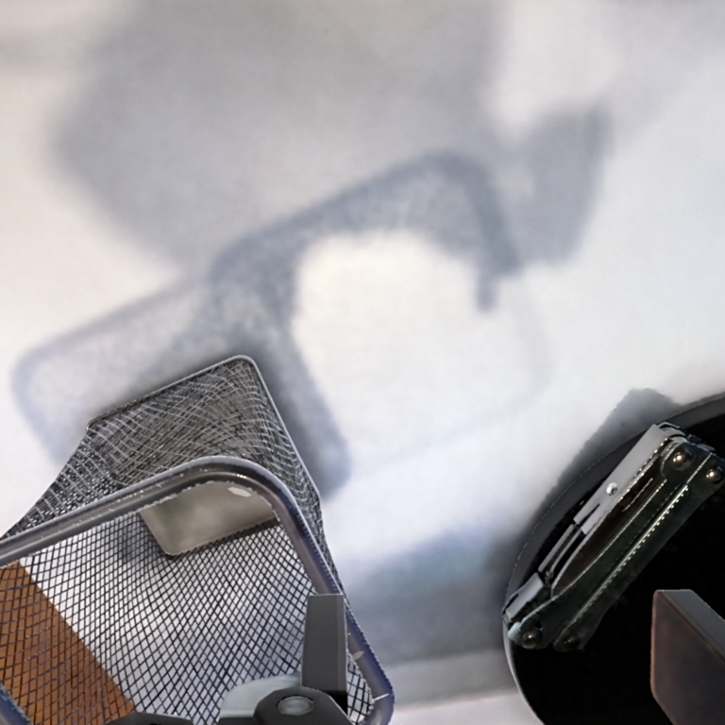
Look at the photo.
shift to point the fingers at the gray pen holder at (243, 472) (cm; use signs: + is right and up): [-5.2, 2.4]
end effector approach distance the multitool (cm): 13.0
the gray pen holder depth (cm): 19.0
